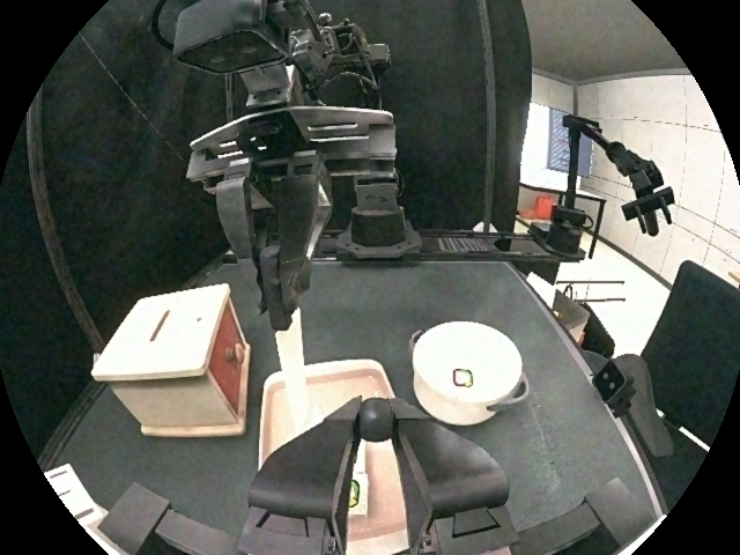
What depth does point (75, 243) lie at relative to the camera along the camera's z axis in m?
0.21

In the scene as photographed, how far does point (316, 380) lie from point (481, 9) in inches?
37.77

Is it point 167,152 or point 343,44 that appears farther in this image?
point 167,152

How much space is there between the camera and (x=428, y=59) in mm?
528

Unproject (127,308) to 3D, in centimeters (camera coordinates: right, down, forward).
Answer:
(-43.8, 5.5, 32.9)

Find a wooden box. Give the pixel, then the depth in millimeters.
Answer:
[179,391], 187 millimeters

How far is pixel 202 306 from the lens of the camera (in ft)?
0.82

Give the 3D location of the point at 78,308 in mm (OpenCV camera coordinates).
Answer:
(-422, 44, 206)

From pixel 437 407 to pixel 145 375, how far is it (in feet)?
0.91

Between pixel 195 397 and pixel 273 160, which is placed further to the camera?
pixel 195 397

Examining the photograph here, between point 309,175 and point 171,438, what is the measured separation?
320 mm

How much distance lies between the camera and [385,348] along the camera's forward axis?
35.3 centimetres

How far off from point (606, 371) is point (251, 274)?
0.40 m

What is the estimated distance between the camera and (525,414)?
23.4 cm

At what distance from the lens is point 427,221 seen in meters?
0.80

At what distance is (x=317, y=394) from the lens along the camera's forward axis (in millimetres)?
281

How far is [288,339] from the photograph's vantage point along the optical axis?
174 mm

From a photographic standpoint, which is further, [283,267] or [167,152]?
[167,152]
